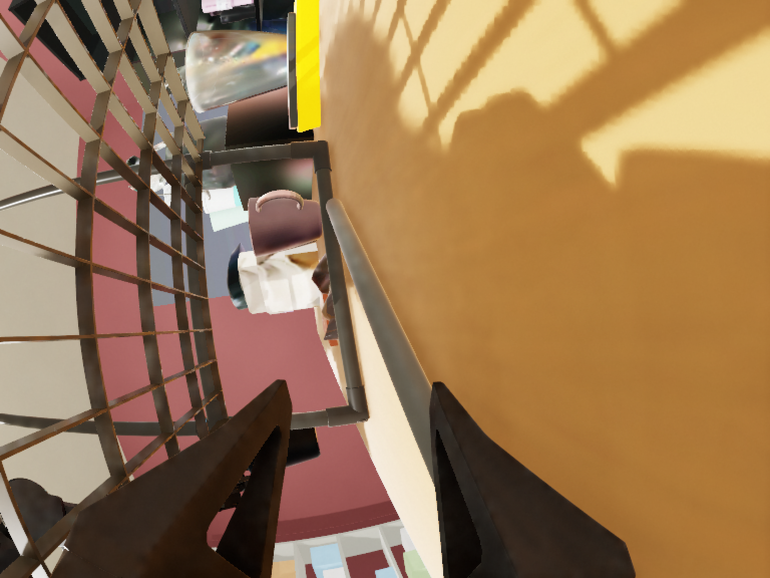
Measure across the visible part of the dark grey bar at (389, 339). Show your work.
Physical size: about 1.3 cm
Edges: (377, 344), (404, 333)
Apparent size = sqrt((404 - 377)^2 + (344 - 333)^2) = 29 px
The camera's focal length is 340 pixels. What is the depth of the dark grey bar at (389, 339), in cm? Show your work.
Depth = focal length * physical size / apparent size = 340 * 1.3 / 29 = 15.2 cm
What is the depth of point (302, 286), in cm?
65.9
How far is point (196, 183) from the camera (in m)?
0.267
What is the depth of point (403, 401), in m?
0.124
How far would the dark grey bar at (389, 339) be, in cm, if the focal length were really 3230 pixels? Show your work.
Depth = focal length * physical size / apparent size = 3230 * 1.3 / 29 = 144.8 cm
